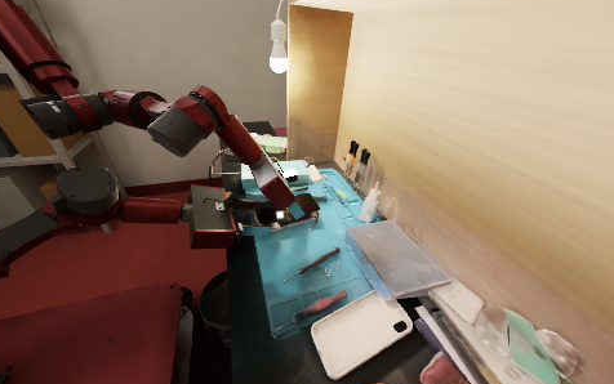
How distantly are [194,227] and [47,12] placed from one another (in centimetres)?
164.5

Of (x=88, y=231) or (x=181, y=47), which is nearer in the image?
(x=181, y=47)

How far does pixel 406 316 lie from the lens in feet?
1.236

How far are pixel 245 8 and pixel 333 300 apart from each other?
169.2cm

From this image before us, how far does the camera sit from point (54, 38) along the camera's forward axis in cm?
121.5

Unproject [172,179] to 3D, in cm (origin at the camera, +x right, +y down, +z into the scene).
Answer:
(-106.8, -9.8, 183.2)

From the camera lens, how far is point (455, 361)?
0.329 meters

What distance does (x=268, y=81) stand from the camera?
163.8 centimetres

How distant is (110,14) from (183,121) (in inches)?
59.87

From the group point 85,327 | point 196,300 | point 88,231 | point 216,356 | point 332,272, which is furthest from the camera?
point 88,231

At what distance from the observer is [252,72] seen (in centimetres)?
157.3

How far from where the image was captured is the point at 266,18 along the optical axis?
1.425m

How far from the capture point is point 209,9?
52.12 inches

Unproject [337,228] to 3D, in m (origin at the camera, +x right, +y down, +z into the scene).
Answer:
(0.078, 0.091, 0.556)

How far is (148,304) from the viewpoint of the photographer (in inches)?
31.91

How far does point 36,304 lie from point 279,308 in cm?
146.3

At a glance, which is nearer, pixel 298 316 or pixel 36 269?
pixel 298 316
